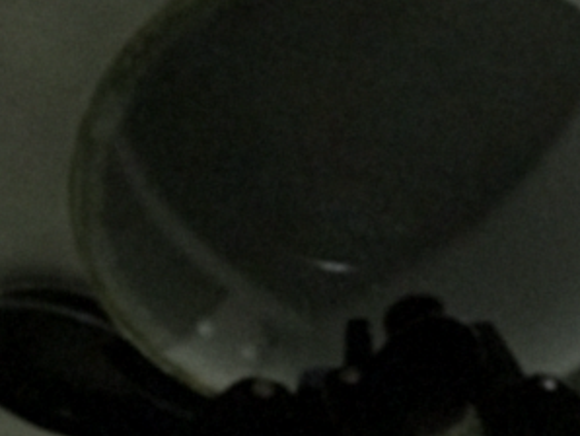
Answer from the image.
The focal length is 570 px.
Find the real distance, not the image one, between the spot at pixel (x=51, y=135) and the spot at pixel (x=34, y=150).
1.8 centimetres
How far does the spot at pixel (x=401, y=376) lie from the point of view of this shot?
14.3 centimetres
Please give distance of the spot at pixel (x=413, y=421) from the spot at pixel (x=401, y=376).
2.3 centimetres
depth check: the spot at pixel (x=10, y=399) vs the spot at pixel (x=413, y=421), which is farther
The spot at pixel (x=10, y=399)
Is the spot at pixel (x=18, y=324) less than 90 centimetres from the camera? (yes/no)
Yes
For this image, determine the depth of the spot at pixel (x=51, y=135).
30.5 centimetres
